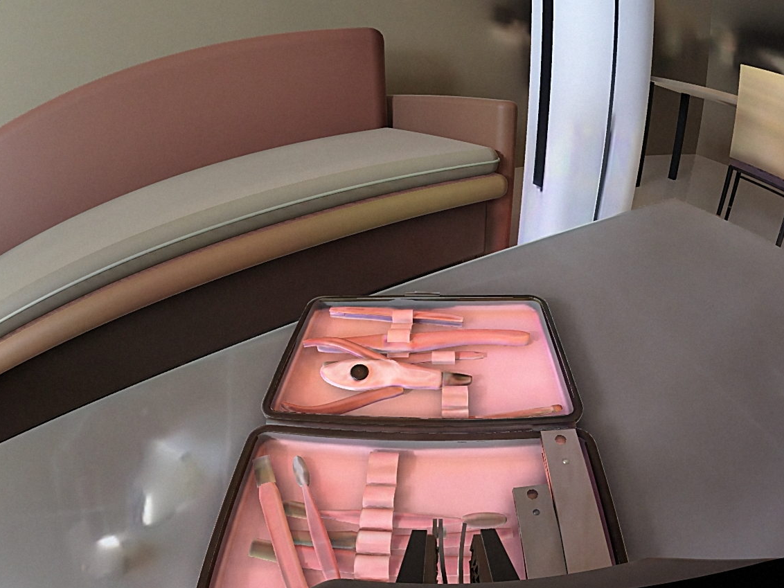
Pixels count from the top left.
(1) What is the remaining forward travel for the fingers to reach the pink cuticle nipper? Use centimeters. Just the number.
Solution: 8.7
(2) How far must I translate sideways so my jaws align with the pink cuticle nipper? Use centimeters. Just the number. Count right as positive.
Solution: -3.7
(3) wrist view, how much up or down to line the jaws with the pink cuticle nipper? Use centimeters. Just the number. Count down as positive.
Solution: -5.3
